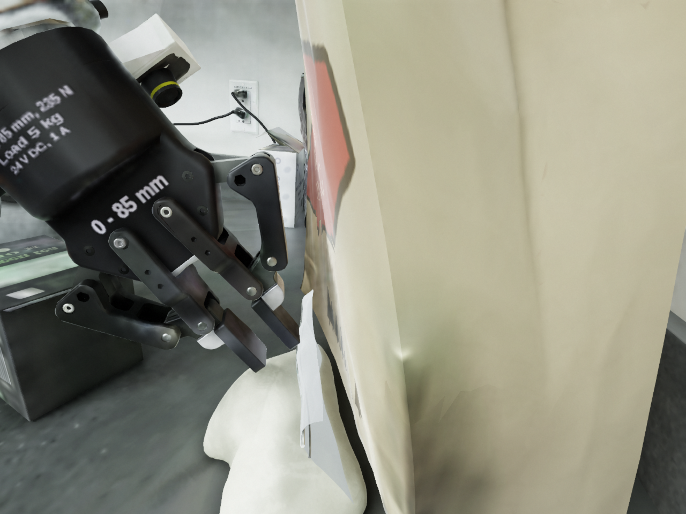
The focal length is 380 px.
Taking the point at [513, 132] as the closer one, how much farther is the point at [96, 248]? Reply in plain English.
I'd say 0.051 m.
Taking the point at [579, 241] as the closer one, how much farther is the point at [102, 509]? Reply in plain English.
I'd say 0.069 m.
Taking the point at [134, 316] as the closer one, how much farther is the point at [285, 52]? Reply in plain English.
I'd say 0.607 m.
